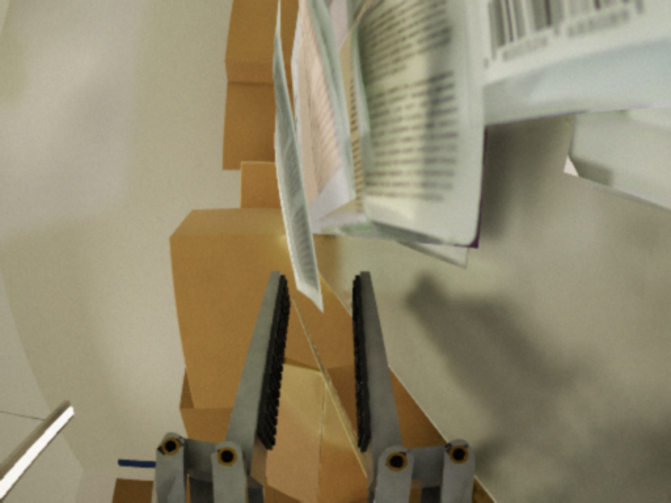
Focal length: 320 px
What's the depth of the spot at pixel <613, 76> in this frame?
28 millimetres.
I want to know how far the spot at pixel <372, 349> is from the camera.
111 millimetres.
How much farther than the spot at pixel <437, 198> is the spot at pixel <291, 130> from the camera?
47 millimetres.
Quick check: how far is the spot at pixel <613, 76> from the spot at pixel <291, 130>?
109 millimetres.
